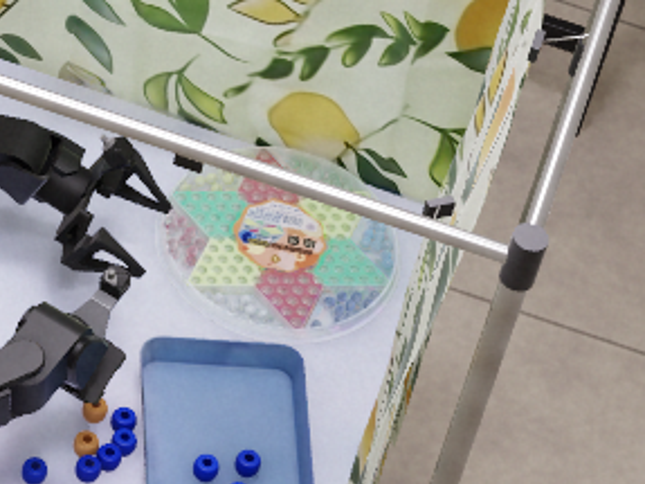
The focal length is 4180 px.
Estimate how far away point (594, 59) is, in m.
3.421
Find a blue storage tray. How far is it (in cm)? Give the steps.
Position in the image: (252, 395)
Endpoints: (144, 448), (309, 440)
Apparent size = sqrt((309 - 144)^2 + (448 - 440)^2) = 165 px
True size: about 18.0 cm
Depth = focal length * true size / apparent size = 4180 * 18.0 / 165 = 456.0 cm
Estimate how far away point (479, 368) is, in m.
3.381
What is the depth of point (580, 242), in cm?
581.6
